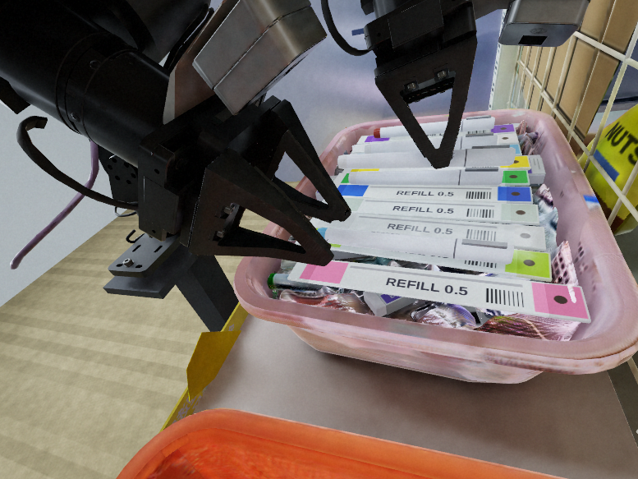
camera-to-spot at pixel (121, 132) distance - 16.0 cm
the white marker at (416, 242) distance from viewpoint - 21.3 cm
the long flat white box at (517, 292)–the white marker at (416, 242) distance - 6.8 cm
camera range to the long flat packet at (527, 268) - 19.0 cm
